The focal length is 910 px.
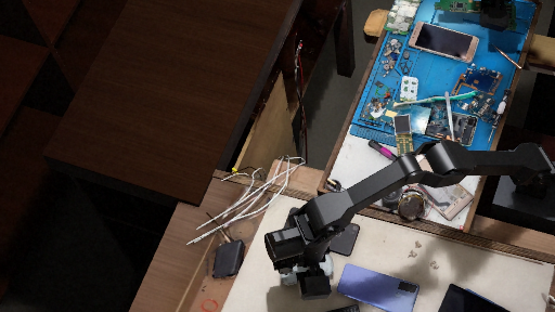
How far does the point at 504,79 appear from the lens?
2.12 meters

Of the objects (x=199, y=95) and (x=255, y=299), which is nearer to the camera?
(x=255, y=299)

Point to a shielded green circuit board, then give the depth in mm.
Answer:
(403, 12), 2225 mm

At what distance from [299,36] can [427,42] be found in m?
0.58

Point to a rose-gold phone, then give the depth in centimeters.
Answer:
(461, 47), 216.3 centimeters

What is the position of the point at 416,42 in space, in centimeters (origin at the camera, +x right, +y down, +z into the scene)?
(33.3, -27.1, 218.0)

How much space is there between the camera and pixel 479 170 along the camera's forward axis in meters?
1.77

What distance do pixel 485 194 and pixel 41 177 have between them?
140.5 centimetres

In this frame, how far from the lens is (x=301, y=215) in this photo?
1751 millimetres

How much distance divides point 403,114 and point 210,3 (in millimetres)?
594

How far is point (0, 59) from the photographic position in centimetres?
260.3

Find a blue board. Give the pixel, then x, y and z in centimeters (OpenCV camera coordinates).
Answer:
(483, 80), at (48.0, -17.5, 212.3)

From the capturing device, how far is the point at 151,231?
2.44m

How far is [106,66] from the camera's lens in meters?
2.27

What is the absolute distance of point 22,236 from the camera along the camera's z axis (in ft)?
9.29

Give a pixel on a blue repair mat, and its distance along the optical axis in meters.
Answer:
[424, 67], 2.162 meters

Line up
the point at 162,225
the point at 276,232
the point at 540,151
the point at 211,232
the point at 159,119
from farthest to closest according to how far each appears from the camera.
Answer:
the point at 162,225, the point at 159,119, the point at 211,232, the point at 540,151, the point at 276,232

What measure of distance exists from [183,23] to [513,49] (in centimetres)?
81.3

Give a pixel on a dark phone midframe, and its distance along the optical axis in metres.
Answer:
[461,133], 2.062 metres

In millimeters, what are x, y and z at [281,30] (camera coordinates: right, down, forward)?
(9, -314, 2286)

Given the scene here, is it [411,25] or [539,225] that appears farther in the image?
[411,25]

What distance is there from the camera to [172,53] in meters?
2.27

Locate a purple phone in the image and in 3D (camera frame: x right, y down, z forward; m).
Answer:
(352, 282), at (0.159, 0.266, 1.922)
